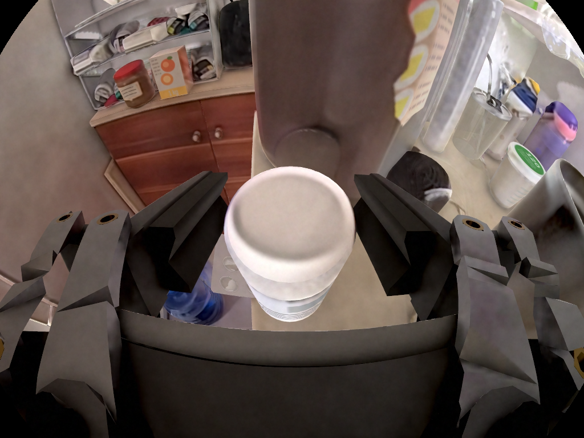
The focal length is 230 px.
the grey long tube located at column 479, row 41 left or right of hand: right
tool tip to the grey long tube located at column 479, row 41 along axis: 0.157 meters
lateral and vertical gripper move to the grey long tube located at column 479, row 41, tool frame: 0.258 meters right, 0.180 meters up
